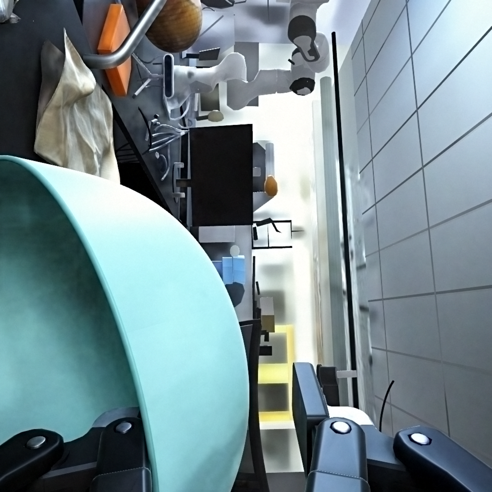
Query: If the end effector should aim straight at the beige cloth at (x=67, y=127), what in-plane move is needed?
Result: 0.140 metres to the left / 0.124 metres up.
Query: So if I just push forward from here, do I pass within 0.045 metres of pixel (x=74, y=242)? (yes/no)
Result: No.
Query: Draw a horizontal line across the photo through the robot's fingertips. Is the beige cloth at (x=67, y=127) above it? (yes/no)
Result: Yes.
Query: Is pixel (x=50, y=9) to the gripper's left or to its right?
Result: Left.
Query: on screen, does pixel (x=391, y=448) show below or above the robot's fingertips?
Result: Below.
